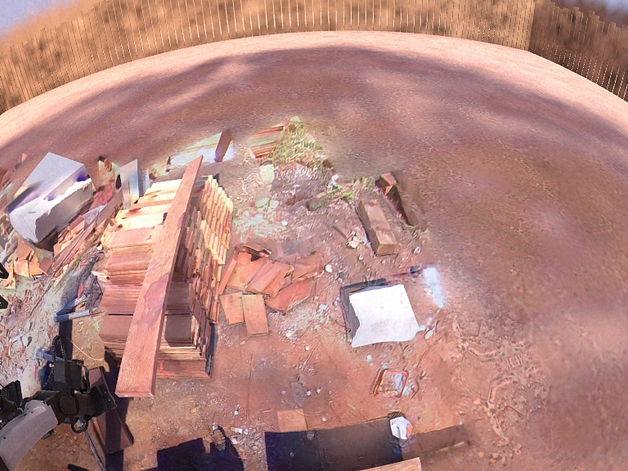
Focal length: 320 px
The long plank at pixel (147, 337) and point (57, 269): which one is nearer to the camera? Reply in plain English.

I'd say the long plank at pixel (147, 337).

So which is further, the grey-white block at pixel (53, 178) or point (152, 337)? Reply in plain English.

The grey-white block at pixel (53, 178) sits farther back.

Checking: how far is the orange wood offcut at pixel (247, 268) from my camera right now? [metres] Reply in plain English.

0.988m or so.

